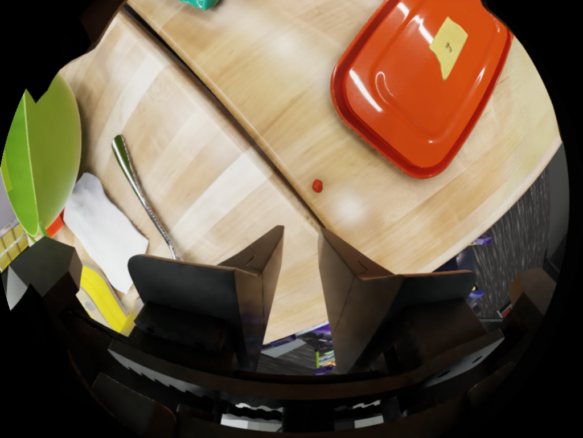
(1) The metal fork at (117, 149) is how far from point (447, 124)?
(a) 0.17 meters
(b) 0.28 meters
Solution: b
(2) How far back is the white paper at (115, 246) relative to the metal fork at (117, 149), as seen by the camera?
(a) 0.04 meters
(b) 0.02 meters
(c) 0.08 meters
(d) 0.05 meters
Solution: d
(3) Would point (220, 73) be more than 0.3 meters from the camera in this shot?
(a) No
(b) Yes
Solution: a
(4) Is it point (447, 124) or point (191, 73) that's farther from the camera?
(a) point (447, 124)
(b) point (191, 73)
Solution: b
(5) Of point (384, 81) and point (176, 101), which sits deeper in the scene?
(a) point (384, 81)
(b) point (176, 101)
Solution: b
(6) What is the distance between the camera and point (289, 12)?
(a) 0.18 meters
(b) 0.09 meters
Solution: b
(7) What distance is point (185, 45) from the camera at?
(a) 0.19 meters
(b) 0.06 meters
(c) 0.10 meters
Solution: c
